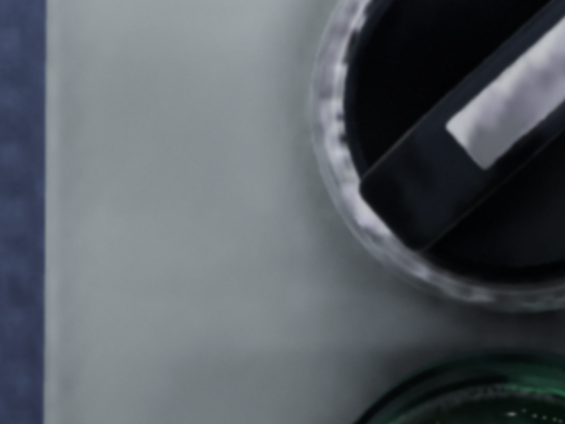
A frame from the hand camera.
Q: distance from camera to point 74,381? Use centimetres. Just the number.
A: 11.8
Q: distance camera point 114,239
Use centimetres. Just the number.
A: 11.7
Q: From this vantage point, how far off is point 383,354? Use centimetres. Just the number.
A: 11.4
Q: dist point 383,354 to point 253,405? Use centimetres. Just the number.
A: 1.1
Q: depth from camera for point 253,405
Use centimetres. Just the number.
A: 11.6
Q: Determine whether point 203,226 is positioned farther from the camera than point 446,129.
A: Yes
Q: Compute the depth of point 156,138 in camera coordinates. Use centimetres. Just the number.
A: 11.6
